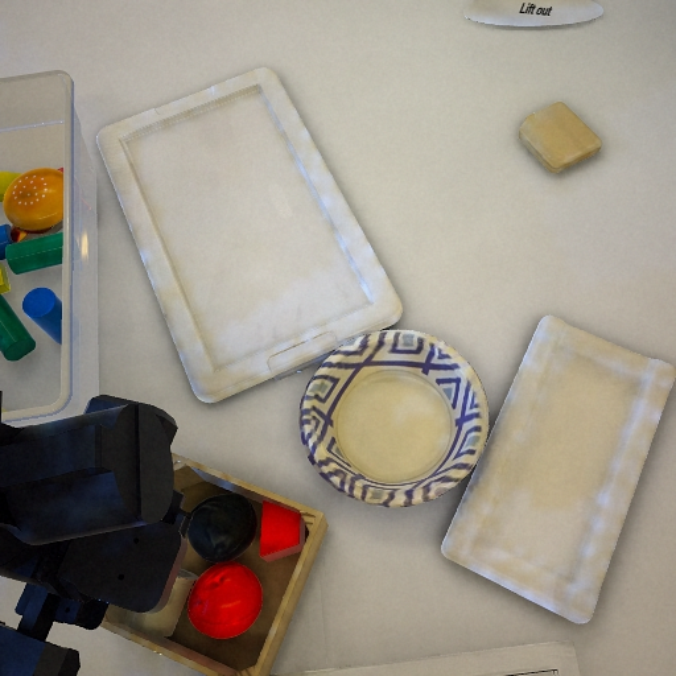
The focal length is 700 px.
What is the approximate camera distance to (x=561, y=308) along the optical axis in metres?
0.64

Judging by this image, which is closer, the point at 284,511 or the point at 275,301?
the point at 284,511

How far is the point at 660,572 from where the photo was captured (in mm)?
551

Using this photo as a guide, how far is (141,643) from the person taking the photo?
49.2 cm

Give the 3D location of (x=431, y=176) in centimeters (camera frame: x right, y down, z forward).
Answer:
(9.4, -16.3, 70.8)

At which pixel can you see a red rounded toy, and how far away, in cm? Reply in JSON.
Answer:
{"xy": [226, 600], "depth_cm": 51.4}

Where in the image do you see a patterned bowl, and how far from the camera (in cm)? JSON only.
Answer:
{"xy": [412, 387], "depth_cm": 61.8}

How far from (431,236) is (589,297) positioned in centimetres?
15.8

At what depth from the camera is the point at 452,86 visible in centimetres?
75.1

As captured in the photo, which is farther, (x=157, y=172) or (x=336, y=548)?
(x=157, y=172)

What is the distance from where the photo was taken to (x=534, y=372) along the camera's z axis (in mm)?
595

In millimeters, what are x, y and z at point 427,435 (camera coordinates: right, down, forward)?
(76, 83, 601)

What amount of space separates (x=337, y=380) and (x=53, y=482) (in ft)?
1.05

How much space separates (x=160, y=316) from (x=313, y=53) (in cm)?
34.8

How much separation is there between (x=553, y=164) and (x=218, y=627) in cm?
51.9

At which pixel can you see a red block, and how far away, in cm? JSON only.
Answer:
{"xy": [285, 535], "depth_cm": 53.5}

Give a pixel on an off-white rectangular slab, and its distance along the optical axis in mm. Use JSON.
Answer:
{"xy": [264, 239], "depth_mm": 681}

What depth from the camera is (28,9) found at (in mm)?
829

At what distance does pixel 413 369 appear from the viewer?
24.23 inches

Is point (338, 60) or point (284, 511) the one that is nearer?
point (284, 511)

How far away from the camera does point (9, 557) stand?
1.166 ft
